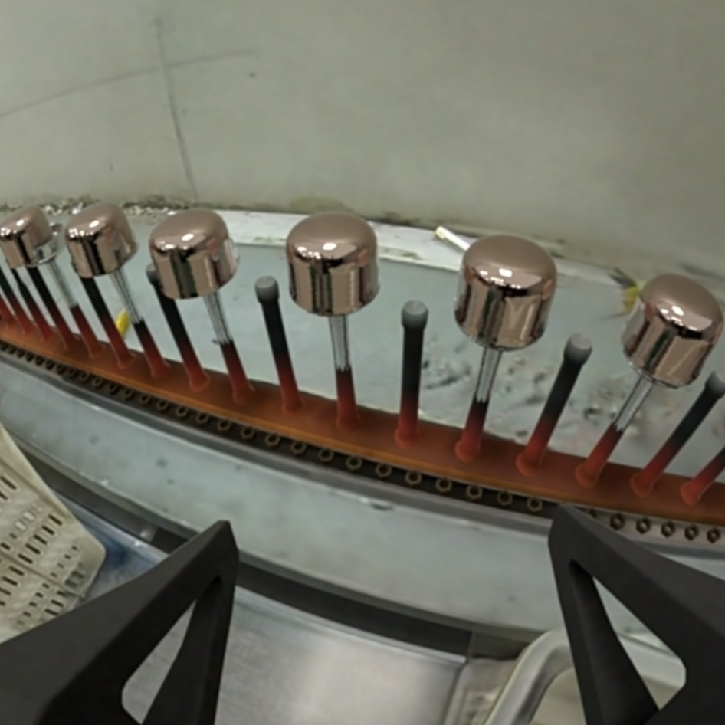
**Question:** please estimate depth for the shiny copper cap near (336, 252)
I need it in cm. Leave out the unit.
**Answer:** 22.9

**Question:** What distance is the spot at (413, 263) from the camera at (cm)? Leave out the unit.
**Answer:** 58.8

**Question:** I'm trying to figure out if the red pin conveyor near (562, 477) or the spot at (663, 654) is closer to the camera. Which?
**Answer:** spot at (663, 654)

